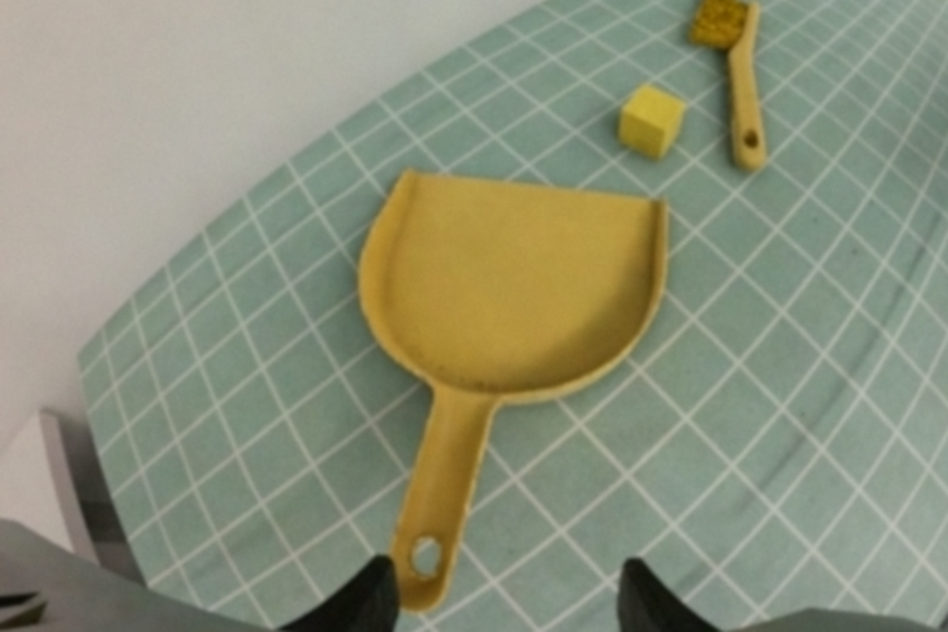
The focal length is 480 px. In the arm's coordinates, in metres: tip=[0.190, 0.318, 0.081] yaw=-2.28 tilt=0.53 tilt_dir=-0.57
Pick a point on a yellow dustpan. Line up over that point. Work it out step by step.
Yellow dustpan: pixel (447, 274)
Spot straight below the gripper: (534, 539)
Error right in the picture ≈ -0.053 m
Error up in the picture ≈ 0.157 m
Picture right, in the arm's axes = (cos(yaw), sin(yaw)) = (cos(-2.28), sin(-2.28)) = (-0.651, -0.759)
Picture up, in the arm's axes = (-sin(yaw), cos(yaw)) = (0.759, -0.651)
Move = error right × picture right + error up × picture up = -0.053 × (-0.651, -0.759) + 0.157 × (0.759, -0.651) = (0.154, -0.062) m
New position = tip + move = (0.190, 0.318) + (0.154, -0.062) = (0.344, 0.256) m
Distance to move = √(0.154² + (-0.062)²) = 0.166 m
Lined up before moving (within 0.02 m)? 0.166 ≥ 0.02, so no
